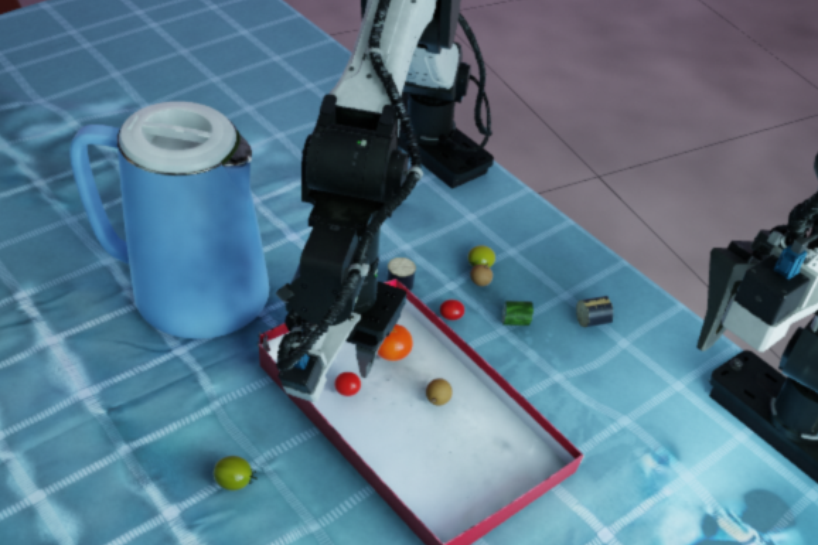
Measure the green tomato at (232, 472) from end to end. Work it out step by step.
Real size ≈ 3.6 cm
Edge pixels: (219, 460), (246, 486)
Size in the image = sqrt((246 - 219)^2 + (486 - 460)^2) = 37 px
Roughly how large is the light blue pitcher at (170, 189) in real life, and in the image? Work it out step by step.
Real size ≈ 25.4 cm
Edge pixels: (144, 107), (217, 336)
Size in the image = sqrt((217 - 144)^2 + (336 - 107)^2) = 240 px
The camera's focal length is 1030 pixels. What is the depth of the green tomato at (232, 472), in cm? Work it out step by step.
Distance = focal length * real size / size in the image = 1030 * 3.6 / 37 = 100.2 cm
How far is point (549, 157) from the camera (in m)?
2.45
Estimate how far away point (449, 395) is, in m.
1.07
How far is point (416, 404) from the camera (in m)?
1.09
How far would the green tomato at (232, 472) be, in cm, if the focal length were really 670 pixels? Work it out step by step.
Distance = focal length * real size / size in the image = 670 * 3.6 / 37 = 65.2 cm
